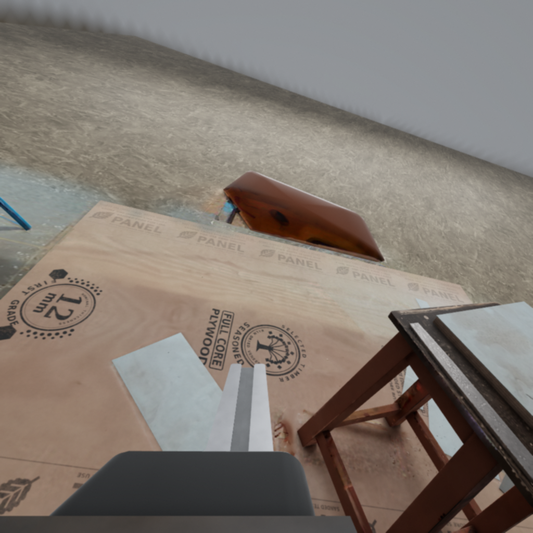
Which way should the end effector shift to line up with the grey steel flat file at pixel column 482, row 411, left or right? right
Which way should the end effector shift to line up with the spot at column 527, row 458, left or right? right
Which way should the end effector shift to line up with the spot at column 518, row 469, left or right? right
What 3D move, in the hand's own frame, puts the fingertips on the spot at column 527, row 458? 32.0 cm right, then 24.2 cm down, then 19.6 cm forward
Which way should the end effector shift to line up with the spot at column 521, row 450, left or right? right
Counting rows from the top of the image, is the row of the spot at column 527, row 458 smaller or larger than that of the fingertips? larger
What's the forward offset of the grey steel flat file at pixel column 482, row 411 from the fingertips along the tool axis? 24.3 cm
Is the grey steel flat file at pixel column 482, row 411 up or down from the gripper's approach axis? down
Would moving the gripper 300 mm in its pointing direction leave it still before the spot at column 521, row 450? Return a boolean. false
